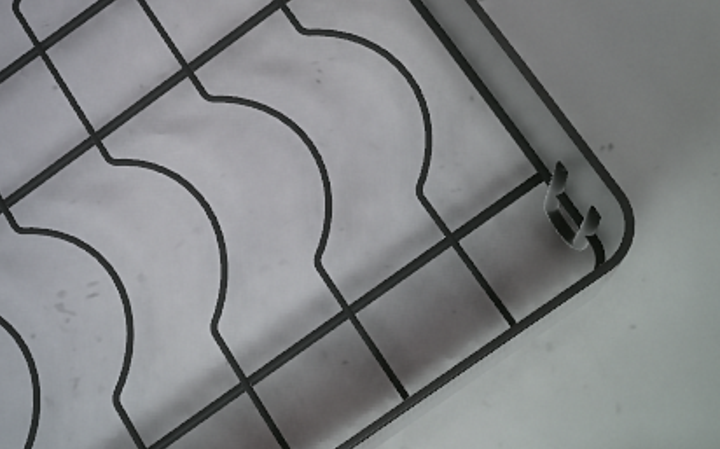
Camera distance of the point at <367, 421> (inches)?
I'd estimate 11.6 in.
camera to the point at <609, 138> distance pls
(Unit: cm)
It's roughly 30.1 cm from the lens.
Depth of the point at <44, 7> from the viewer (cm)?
Maybe 34.1 cm.
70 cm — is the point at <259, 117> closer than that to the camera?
yes
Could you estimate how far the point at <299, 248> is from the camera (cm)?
Roughly 30.9 cm from the viewpoint.
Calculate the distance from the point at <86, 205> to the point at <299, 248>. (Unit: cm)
~7.4 cm
